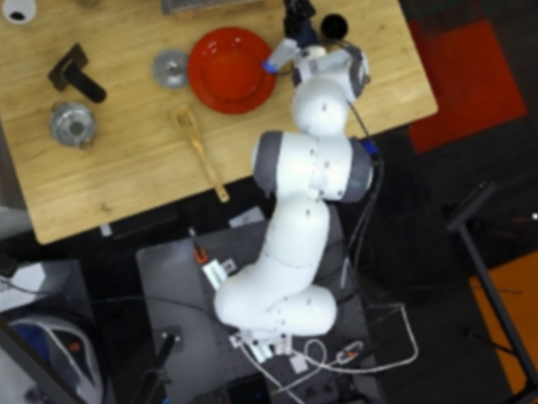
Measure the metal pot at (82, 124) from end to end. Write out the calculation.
Physical size ≈ 12.3 cm
Endpoints: (49, 125), (96, 125)
Size in the image = 96 − 49 = 47 px
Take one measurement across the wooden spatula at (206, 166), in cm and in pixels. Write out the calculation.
Physical size ≈ 29.9 cm
Endpoints: (177, 107), (224, 201)
Size in the image = √((224 − 177)² + (201 − 107)²) = 105 px
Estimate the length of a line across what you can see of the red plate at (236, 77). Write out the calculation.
Physical size ≈ 25.5 cm
Endpoints: (222, 27), (239, 113)
Size in the image = √((239 − 222)² + (113 − 27)²) = 88 px
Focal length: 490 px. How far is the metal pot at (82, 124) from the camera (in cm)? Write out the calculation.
Distance = focal length × physical size / size in the image = 490 × 12.3 / 47 = 128.2 cm
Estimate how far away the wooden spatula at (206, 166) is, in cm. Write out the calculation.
Distance = focal length × physical size / size in the image = 490 × 29.9 / 105 = 139.5 cm
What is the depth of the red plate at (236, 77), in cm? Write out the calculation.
Distance = focal length × physical size / size in the image = 490 × 25.5 / 88 = 142.0 cm
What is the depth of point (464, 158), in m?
2.31
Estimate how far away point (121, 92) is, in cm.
139.8
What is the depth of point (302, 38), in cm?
128.8
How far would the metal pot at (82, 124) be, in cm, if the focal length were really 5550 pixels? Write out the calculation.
Distance = focal length × physical size / size in the image = 5550 × 12.3 / 47 = 1452.4 cm
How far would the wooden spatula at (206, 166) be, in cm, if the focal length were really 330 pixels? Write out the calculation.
Distance = focal length × physical size / size in the image = 330 × 29.9 / 105 = 94.0 cm
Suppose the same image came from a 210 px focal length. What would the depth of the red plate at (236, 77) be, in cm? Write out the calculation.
Distance = focal length × physical size / size in the image = 210 × 25.5 / 88 = 60.9 cm
